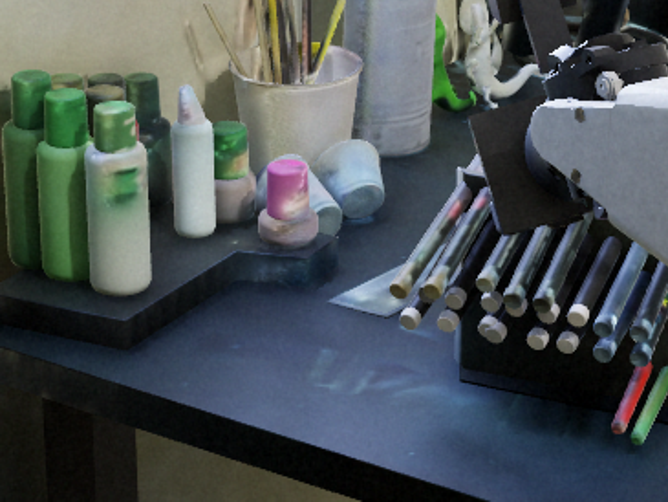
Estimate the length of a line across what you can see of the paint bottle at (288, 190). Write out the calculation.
Real size ≈ 5.4 cm
Endpoints: (288, 159), (288, 245)
Apparent size = 245 - 159 = 86 px
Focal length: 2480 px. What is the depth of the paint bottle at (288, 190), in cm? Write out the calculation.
Distance = focal length * real size / apparent size = 2480 * 5.4 / 86 = 155.7 cm
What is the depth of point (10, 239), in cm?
152.0
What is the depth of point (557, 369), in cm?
143.3
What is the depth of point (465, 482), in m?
1.331
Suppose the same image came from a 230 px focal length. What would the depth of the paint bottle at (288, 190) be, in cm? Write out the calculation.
Distance = focal length * real size / apparent size = 230 * 5.4 / 86 = 14.4 cm
